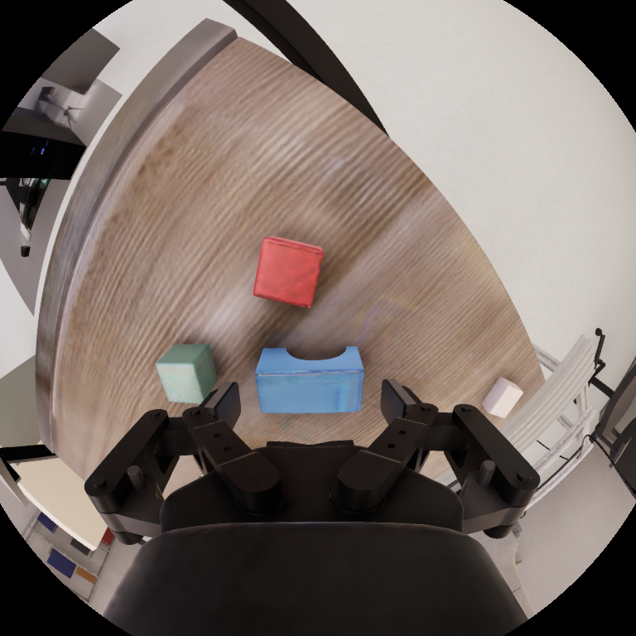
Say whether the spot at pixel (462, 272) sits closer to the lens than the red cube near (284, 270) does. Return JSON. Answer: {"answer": false}
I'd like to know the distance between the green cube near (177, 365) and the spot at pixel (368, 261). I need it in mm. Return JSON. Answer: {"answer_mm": 130}
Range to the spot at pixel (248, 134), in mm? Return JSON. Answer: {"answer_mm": 118}
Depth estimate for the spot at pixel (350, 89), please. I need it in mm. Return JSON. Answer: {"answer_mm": 114}
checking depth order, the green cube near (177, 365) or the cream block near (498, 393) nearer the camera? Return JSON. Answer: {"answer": "green cube"}
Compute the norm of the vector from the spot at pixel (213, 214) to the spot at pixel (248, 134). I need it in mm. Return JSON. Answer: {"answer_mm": 53}
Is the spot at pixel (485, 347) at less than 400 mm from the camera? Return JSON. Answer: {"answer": true}
